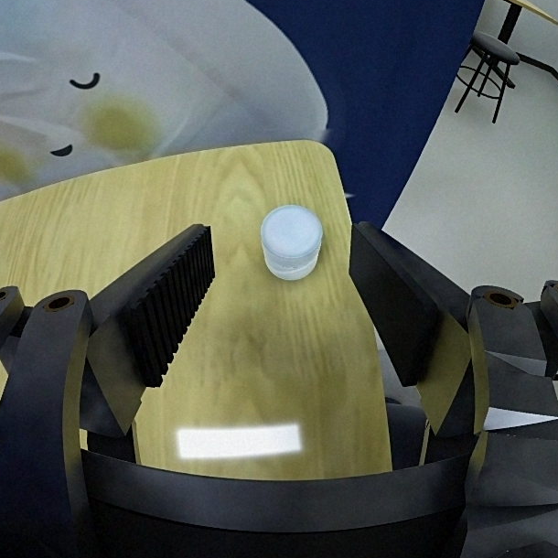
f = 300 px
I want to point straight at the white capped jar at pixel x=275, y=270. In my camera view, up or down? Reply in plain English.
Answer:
To point right at the white capped jar at pixel x=275, y=270, the image-frame shift for the gripper is down.
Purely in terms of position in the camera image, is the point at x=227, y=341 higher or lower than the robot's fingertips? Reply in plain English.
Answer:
The point at x=227, y=341 is lower in the camera image.
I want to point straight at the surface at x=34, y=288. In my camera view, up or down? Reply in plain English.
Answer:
To point right at the surface at x=34, y=288, the image-frame shift for the gripper is down.
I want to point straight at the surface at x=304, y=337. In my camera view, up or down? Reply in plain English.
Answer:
To point right at the surface at x=304, y=337, the image-frame shift for the gripper is down.
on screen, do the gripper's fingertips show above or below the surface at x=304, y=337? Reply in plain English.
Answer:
The gripper's fingertips appear above the surface at x=304, y=337 in the image.
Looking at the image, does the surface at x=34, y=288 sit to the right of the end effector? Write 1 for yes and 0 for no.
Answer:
0
